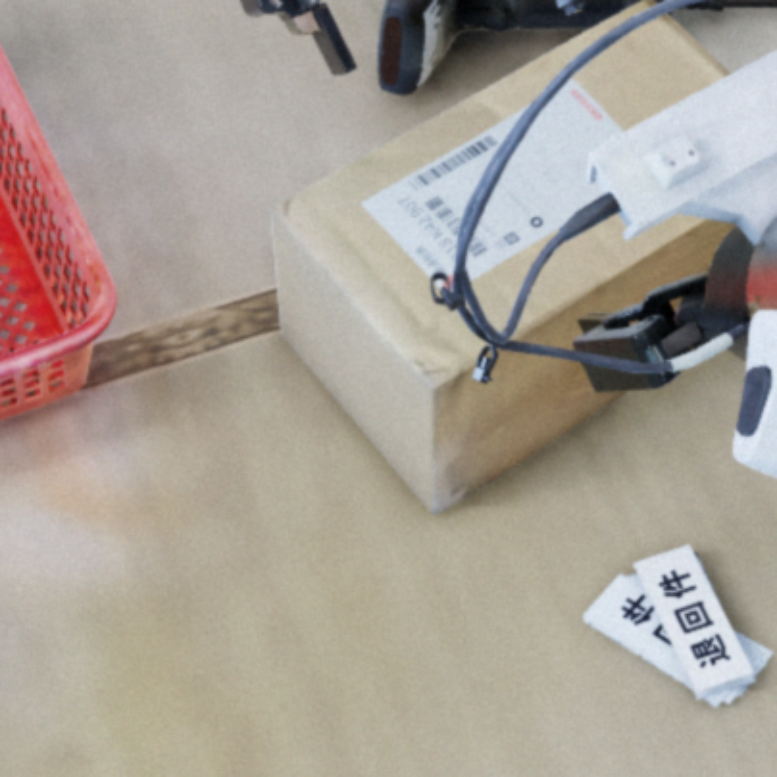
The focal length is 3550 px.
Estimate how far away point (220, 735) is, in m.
1.708
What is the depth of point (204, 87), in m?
1.962
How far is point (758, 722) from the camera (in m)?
1.700
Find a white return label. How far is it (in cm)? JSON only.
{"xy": [670, 595], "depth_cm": 173.5}
